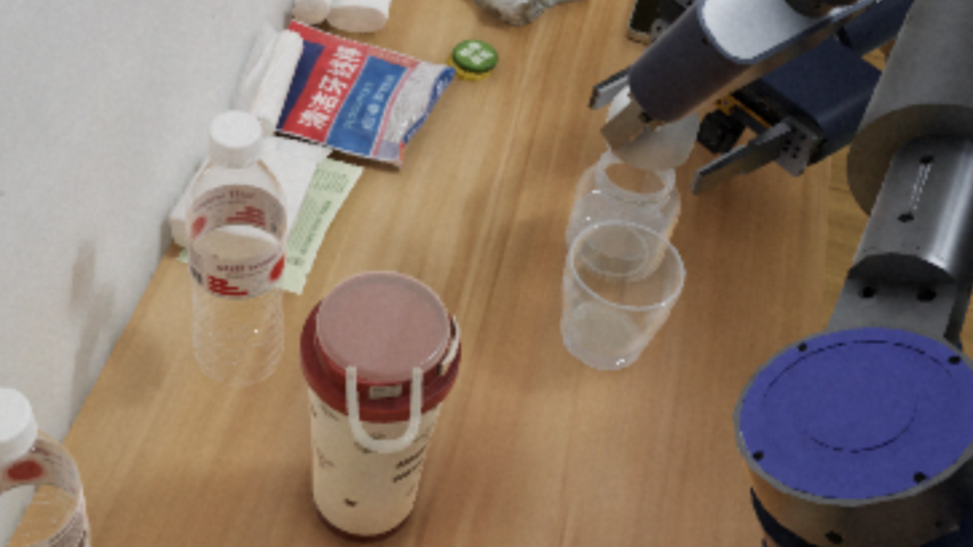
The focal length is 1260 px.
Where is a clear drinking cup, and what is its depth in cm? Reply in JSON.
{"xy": [636, 282], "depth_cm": 89.9}
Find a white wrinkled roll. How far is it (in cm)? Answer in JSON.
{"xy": [258, 89], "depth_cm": 101.2}
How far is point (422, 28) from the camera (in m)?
1.134
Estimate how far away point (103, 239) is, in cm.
81.3
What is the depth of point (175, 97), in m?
0.883
